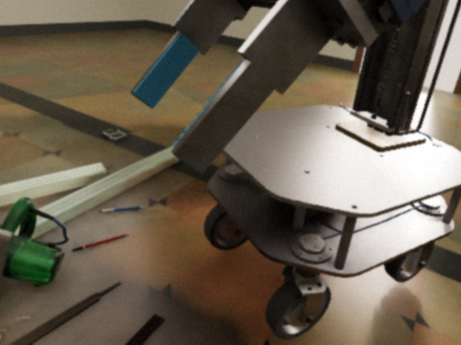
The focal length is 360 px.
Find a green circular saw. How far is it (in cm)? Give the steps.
Location: (13, 259)
Edge pixels: (24, 197), (24, 280)
Size in pixels = 280 - 197 = 83 px
Real size: about 20.7 cm
Distance from the camera = focal length * real size / size in pixels = 360 * 20.7 / 83 = 89.8 cm
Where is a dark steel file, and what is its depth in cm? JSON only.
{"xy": [75, 309], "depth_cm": 87.3}
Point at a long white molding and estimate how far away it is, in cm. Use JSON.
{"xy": [114, 187], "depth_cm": 130.7}
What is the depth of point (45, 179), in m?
1.289
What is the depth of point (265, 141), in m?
0.870
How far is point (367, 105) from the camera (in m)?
0.982
